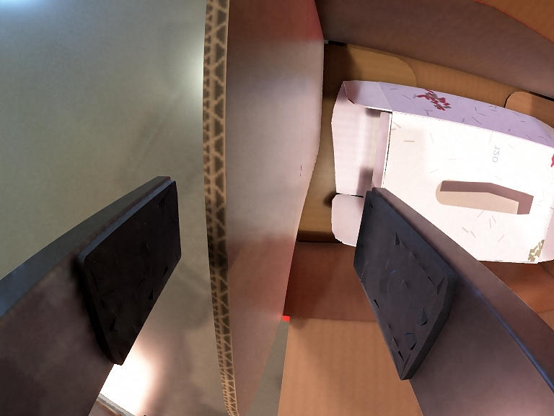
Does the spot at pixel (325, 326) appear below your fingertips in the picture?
yes
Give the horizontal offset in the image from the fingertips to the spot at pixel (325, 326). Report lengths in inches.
1.4 to the right
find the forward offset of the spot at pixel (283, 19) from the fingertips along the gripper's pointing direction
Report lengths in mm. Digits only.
28
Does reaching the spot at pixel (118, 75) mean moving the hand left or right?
left
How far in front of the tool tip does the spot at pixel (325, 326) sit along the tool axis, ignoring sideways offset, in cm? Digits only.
7.5
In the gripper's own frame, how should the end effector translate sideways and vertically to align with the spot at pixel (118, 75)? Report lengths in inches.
6.9 to the left, then 3.2 up
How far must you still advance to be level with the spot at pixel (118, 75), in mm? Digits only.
226
